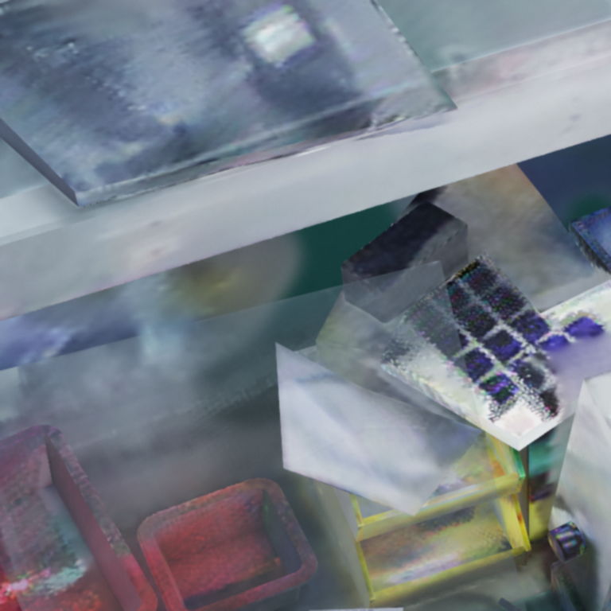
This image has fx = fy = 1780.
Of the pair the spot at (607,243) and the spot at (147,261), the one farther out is the spot at (607,243).
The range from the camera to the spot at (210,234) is 101.8 cm.
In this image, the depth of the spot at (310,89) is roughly 102.0 cm.
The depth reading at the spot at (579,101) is 105.0 cm.
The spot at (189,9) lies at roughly 105.6 cm from the camera.
